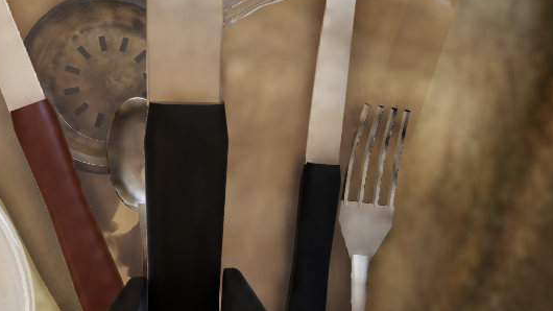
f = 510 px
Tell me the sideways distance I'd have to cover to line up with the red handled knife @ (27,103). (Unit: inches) 2.4 inches to the left, approximately.
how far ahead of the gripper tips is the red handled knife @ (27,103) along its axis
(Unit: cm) 9.4 centimetres or so.
